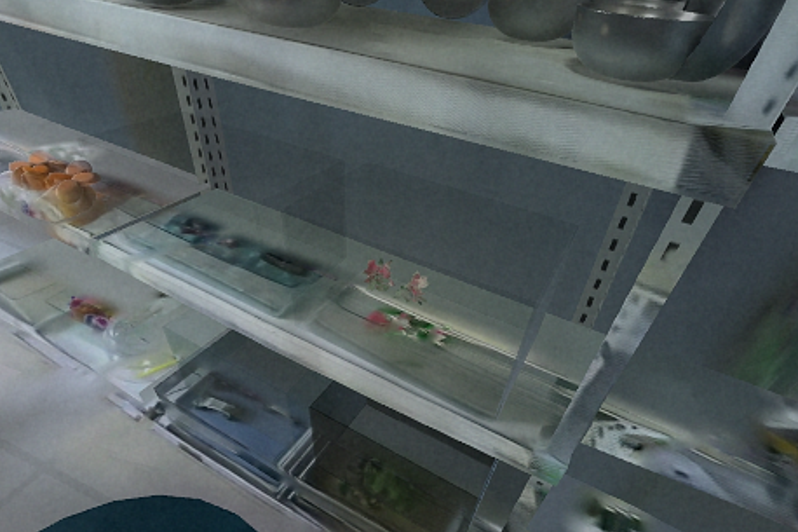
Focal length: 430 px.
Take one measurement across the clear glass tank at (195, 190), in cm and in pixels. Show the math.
Physical size ≈ 29.2 cm
Edges: (165, 263), (224, 124)
Size in the image = √((224 − 165)² + (263 − 124)²) = 151 px
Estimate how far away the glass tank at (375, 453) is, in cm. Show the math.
Physical size ≈ 36.5 cm
Edges: (310, 420), (478, 505)
Size in the image = √((478 − 310)² + (505 − 420)²) = 188 px
Depth = focal length × physical size ÷ size in the image = 430 × 36.5 ÷ 188 = 83.5 cm
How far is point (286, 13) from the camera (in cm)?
41.7
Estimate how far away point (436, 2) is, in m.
0.590
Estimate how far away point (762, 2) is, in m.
0.304
